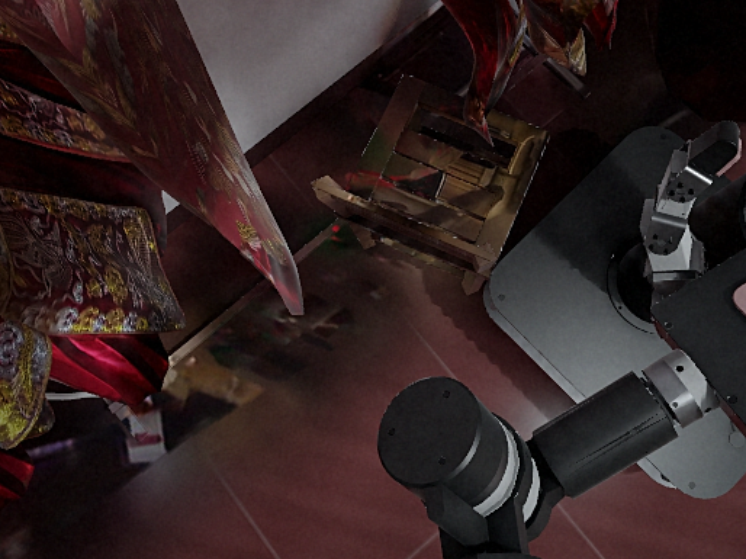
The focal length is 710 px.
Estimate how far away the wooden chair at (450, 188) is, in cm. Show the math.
Actual size: about 34.9 cm
Edges: (364, 151), (515, 216)
Size in the image = sqrt((515 - 364)^2 + (216 - 151)^2) = 164 px
Depth = focal length * actual size / size in the image = 710 * 34.9 / 164 = 151.1 cm
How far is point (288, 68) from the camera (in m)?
1.642
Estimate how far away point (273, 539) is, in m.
1.703
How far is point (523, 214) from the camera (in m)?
1.857
